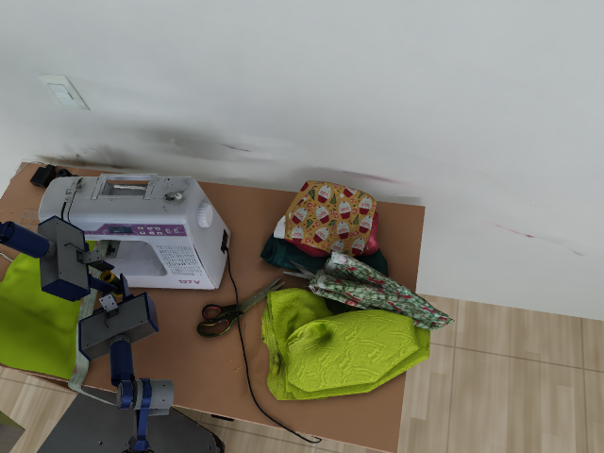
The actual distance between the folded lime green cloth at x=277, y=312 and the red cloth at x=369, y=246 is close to 0.28 meters.
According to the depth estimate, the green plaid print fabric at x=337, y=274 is 1.22 meters from the camera.
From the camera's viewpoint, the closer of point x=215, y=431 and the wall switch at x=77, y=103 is the wall switch at x=77, y=103.
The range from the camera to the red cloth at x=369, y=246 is 1.23 meters.
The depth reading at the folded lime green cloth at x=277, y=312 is 1.23 meters.
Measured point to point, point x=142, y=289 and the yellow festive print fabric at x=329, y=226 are 0.52 meters apart.
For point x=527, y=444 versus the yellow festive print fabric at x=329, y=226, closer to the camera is the yellow festive print fabric at x=329, y=226.
